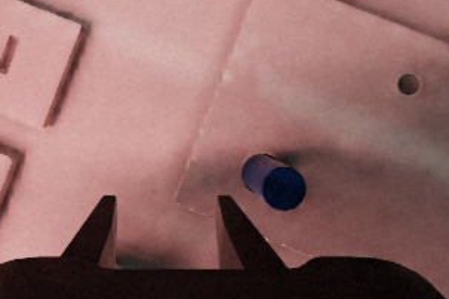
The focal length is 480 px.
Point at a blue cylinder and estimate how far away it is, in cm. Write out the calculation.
Position in the image: (289, 190)
Opposite edges: (264, 201), (282, 163)
Apparent size = √((282 − 264)² + (201 − 163)²) = 42 px
Actual size ≈ 1.5 cm
Depth = focal length × actual size ÷ apparent size = 480 × 1.5 ÷ 42 = 17.1 cm
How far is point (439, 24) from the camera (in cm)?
21.7
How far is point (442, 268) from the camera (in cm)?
20.5
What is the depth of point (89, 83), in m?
0.218
